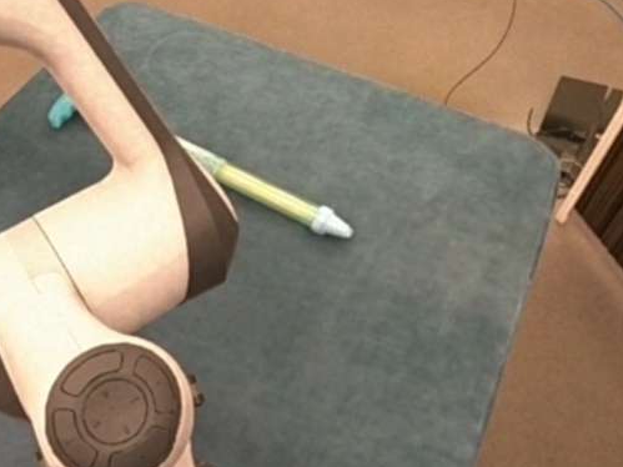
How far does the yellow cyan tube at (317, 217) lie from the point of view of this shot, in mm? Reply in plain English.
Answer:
Approximately 838 millimeters.
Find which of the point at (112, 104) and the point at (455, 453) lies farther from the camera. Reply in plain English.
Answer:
My answer is the point at (455, 453).
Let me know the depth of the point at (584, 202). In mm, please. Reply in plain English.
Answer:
The depth is 1675 millimeters.
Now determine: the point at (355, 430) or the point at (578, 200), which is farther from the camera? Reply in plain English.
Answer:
The point at (578, 200) is further away.
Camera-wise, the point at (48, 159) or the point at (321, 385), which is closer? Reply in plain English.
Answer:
The point at (321, 385) is nearer the lens.
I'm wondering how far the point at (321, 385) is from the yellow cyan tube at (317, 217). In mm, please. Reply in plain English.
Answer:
roughly 190 millimeters
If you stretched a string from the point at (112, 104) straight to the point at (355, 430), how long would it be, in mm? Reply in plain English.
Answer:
Roughly 448 millimeters.
